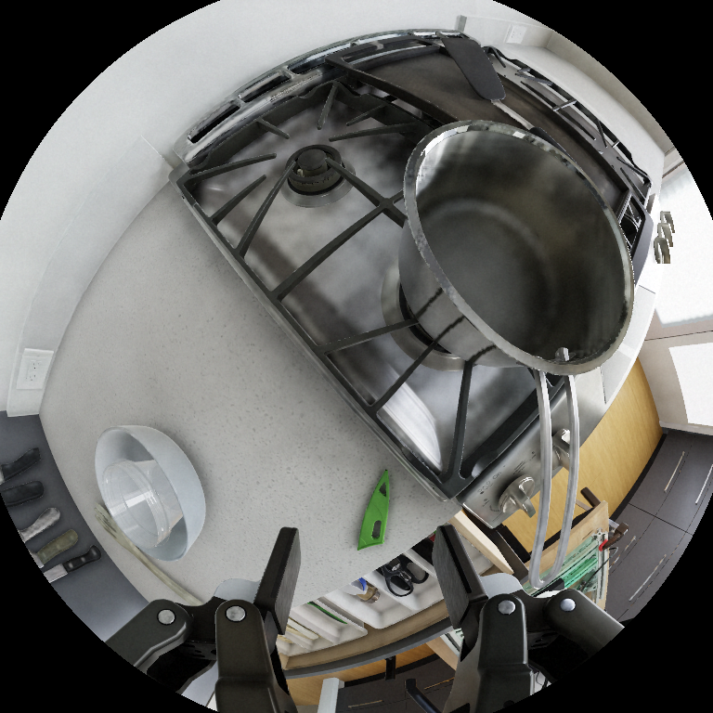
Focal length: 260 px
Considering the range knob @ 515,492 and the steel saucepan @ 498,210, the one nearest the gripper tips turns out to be the range knob.
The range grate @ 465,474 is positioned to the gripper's right.
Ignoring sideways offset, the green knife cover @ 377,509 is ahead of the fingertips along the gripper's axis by 146 mm.
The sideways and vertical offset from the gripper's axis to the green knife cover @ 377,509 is 18 mm to the right and 103 mm down.
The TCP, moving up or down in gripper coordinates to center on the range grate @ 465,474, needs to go 47 mm down.
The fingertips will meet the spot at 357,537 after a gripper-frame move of 3 mm to the left, 148 mm down and 146 mm forward.
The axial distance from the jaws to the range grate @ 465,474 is 117 mm.
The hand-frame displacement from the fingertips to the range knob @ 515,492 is 154 mm to the right, 75 mm down and 111 mm forward.
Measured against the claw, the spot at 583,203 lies right.
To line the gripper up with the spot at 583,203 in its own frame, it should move 174 mm to the right and 187 mm up.
